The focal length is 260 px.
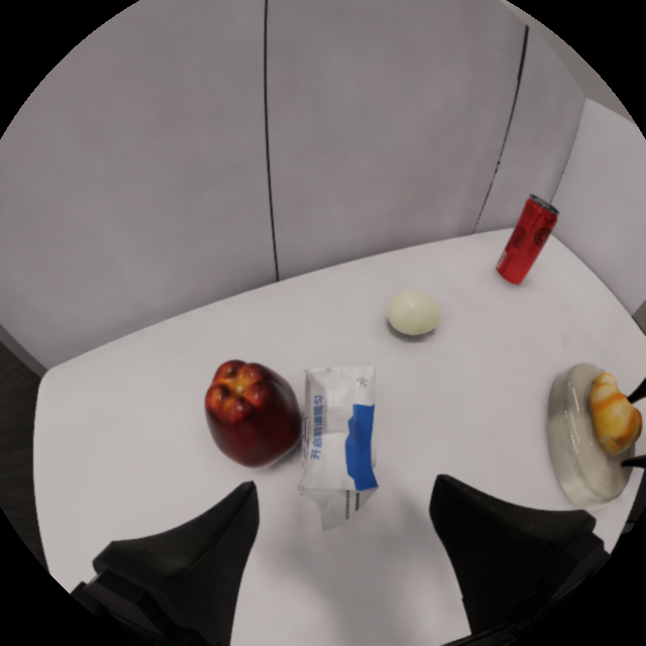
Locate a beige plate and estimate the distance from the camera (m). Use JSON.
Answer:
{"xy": [567, 414], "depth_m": 0.173}

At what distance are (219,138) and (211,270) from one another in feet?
0.474

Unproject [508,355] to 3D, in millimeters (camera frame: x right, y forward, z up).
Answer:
(229, 257, -41)

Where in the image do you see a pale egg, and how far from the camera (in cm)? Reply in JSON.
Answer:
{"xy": [413, 313], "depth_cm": 24.0}

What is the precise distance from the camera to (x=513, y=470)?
0.171 metres

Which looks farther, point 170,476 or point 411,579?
point 170,476

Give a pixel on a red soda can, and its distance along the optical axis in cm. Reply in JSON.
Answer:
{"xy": [525, 236], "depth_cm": 27.9}

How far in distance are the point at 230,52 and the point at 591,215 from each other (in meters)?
0.848

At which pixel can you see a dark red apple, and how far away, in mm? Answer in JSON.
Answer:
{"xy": [255, 411], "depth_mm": 140}

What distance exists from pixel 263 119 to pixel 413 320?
23.7 cm

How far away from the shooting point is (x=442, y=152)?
268 millimetres

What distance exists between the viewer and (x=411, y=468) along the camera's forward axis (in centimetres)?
18.4

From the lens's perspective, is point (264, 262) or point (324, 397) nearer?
point (324, 397)

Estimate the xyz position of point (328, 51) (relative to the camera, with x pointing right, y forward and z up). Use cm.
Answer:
(0.5, 13.6, 24.3)

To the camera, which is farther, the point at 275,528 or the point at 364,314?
the point at 364,314

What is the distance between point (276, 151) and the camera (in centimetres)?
20.1

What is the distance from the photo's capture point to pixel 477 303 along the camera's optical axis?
1.022 feet

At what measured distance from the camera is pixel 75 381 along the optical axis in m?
0.212

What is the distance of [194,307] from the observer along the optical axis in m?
0.292

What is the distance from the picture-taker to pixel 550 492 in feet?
0.483

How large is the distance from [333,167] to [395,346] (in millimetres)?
204
